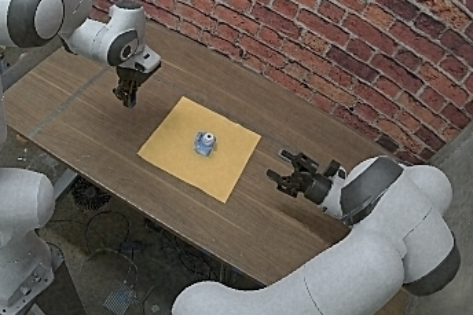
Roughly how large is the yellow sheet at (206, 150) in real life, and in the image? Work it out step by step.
Physical size ≈ 29.8 cm
Edge pixels: (160, 125), (243, 170)
Apparent size = √((243 - 160)² + (170 - 125)²) = 94 px
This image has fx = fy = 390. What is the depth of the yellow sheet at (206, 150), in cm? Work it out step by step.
Distance from the camera = focal length × physical size / apparent size = 390 × 29.8 / 94 = 123.6 cm
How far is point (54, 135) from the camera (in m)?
1.134
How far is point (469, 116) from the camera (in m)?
1.067
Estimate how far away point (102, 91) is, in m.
1.257
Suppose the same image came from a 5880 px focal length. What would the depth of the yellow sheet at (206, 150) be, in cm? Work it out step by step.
Distance from the camera = focal length × physical size / apparent size = 5880 × 29.8 / 94 = 1864.1 cm
